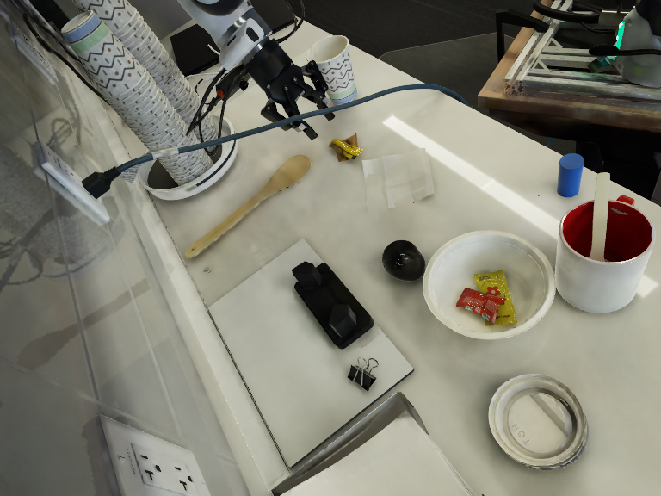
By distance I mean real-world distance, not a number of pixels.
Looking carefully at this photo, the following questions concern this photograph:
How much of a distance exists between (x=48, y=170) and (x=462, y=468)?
1.953 feet

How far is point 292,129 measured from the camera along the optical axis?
0.968 metres

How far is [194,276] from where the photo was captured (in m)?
0.807

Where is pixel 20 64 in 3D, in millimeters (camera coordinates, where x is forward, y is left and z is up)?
(814, 557, 330)

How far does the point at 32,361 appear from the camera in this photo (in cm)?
28.6

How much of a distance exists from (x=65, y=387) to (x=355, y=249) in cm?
48.5

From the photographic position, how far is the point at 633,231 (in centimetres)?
51.1

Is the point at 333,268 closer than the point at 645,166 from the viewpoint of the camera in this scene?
Yes

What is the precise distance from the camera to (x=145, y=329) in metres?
0.495

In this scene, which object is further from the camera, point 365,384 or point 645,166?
point 645,166

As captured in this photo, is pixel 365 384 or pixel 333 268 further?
pixel 333 268

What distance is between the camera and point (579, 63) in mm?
860

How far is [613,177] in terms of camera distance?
37.27 inches

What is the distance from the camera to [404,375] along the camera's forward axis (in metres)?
0.573

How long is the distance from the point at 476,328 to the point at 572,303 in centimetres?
11.8

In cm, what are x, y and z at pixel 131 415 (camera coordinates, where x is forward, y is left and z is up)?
(34.9, 15.4, -12.9)

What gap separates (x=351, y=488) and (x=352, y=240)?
389 mm

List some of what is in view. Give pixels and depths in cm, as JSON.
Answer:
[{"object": "snack packet", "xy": [349, 148], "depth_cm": 84.5}, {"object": "black stand", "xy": [345, 325], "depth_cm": 60.3}, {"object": "white lid", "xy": [544, 429], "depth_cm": 47.4}, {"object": "white bowl", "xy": [470, 260], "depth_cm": 62.1}, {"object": "board", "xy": [291, 379], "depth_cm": 62.2}, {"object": "wooden spoon", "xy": [302, 166], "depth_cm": 88.1}]
